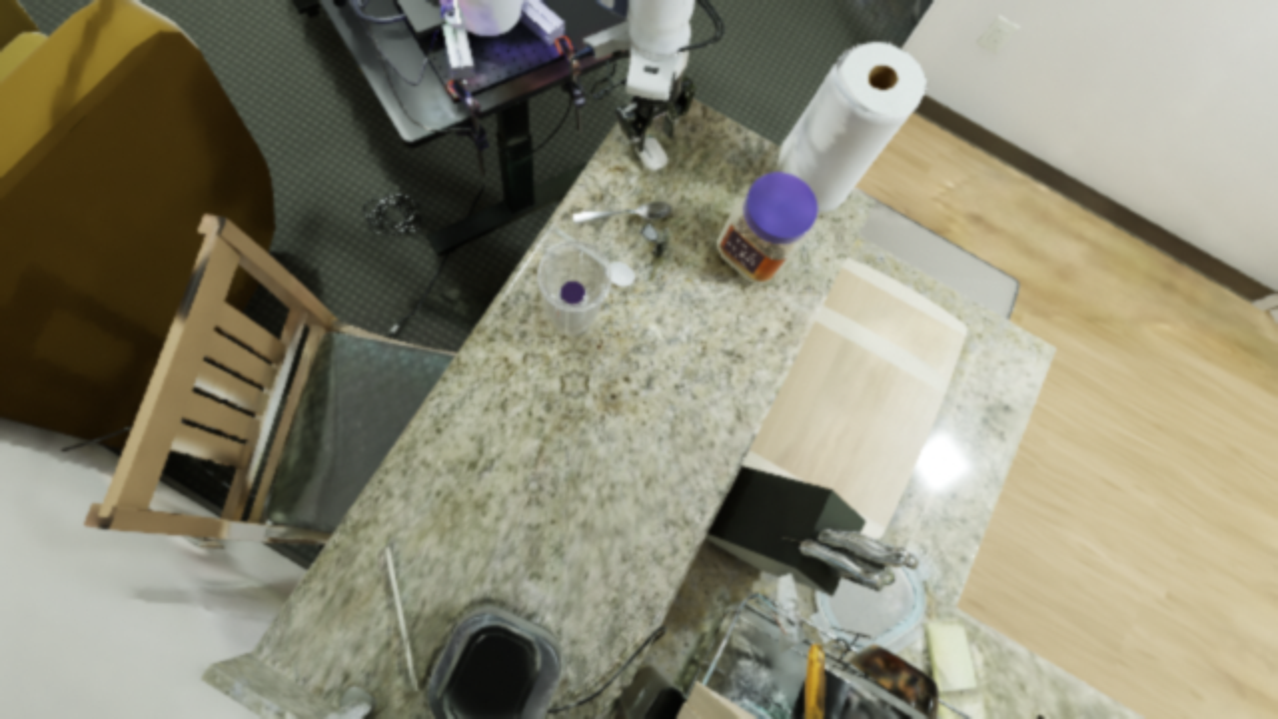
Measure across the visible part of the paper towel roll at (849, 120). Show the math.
Physical size ≈ 13.7 cm
Edge pixels: (814, 94), (884, 147)
Apparent size = √((884 - 814)² + (147 - 94)²) = 88 px
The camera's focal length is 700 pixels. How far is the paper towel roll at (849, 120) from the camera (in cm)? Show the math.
Depth = focal length × physical size / apparent size = 700 × 13.7 / 88 = 109.0 cm
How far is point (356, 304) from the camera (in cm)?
212.7
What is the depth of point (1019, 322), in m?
2.382
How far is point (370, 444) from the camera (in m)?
1.412
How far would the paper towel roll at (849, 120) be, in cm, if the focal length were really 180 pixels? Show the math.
Depth = focal length × physical size / apparent size = 180 × 13.7 / 88 = 28.0 cm
